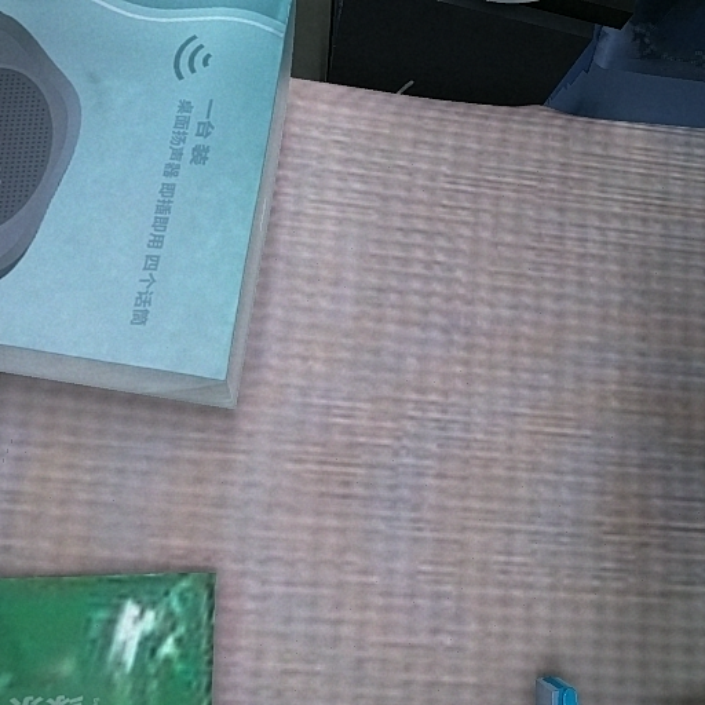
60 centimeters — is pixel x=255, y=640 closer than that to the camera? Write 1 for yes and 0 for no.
1
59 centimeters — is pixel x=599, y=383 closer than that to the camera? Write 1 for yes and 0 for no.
1
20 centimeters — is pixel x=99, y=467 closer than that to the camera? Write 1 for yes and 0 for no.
0
